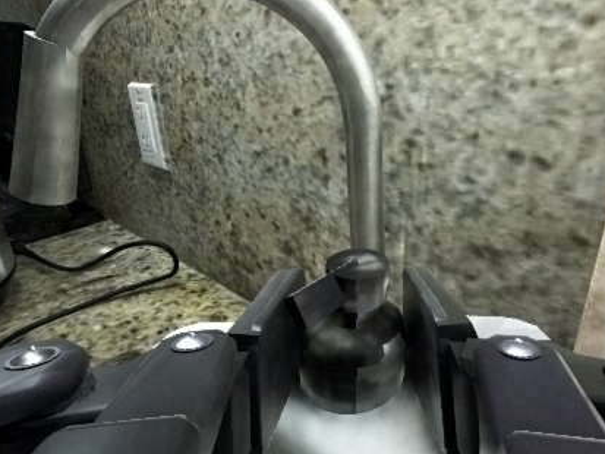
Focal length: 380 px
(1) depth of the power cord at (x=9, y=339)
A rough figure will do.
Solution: 0.49 m
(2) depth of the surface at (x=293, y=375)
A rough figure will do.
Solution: 0.09 m
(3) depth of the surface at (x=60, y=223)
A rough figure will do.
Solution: 0.76 m
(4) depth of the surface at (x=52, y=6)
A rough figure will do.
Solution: 0.21 m
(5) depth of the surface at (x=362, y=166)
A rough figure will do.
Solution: 0.23 m
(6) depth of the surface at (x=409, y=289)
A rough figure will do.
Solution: 0.09 m
